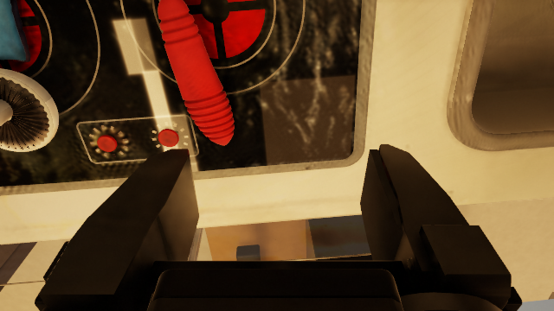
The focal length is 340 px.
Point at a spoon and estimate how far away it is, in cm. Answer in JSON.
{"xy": [184, 54], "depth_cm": 16.3}
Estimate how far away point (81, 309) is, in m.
0.063
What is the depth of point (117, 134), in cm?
20.3
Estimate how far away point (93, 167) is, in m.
0.214
